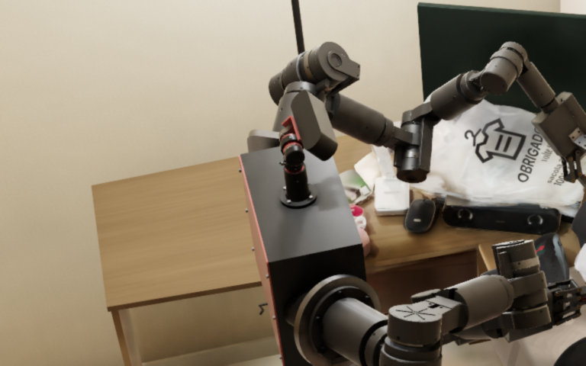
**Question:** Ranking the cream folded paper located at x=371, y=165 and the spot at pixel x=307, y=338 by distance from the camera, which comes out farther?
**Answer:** The cream folded paper located at x=371, y=165

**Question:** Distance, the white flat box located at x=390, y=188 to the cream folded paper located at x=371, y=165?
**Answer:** 0.10 m

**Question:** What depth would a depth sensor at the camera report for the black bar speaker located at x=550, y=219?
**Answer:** 3.36 m

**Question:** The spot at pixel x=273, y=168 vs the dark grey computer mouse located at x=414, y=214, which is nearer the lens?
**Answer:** The spot at pixel x=273, y=168

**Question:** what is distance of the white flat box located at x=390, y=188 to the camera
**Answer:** 3.53 m

